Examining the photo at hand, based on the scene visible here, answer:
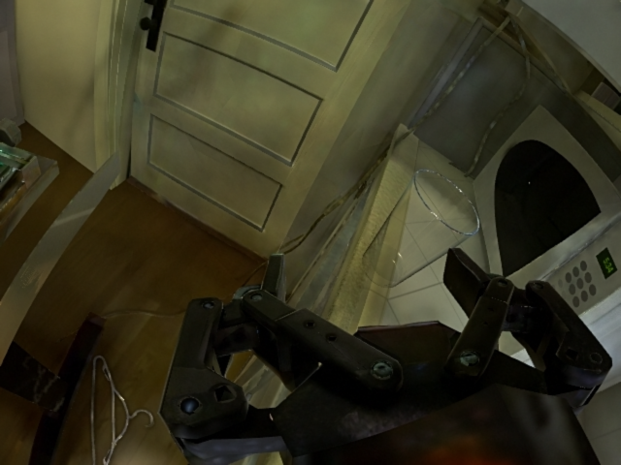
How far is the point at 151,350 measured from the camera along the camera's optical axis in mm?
982

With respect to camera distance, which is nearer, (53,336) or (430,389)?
(430,389)

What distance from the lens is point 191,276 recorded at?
123.7 cm

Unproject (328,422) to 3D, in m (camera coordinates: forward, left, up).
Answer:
(0.067, -0.004, -0.047)

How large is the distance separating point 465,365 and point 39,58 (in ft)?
6.258

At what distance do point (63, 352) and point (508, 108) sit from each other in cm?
154.3

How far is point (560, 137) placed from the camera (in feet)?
1.262

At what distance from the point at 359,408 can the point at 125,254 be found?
135.9cm

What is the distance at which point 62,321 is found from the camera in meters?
0.881

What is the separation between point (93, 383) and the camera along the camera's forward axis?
0.805 m

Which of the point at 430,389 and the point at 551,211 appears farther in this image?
the point at 551,211

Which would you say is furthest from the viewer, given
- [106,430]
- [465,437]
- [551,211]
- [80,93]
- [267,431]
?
[80,93]

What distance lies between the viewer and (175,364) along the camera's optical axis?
0.081 m

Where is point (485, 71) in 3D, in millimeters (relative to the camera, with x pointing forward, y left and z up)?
(548, -386, 356)

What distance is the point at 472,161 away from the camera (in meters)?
0.692

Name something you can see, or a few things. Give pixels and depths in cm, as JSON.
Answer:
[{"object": "tall clear glass", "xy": [405, 235], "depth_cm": 29.8}]

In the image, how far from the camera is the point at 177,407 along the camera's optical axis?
0.067 meters

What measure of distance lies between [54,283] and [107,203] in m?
0.475
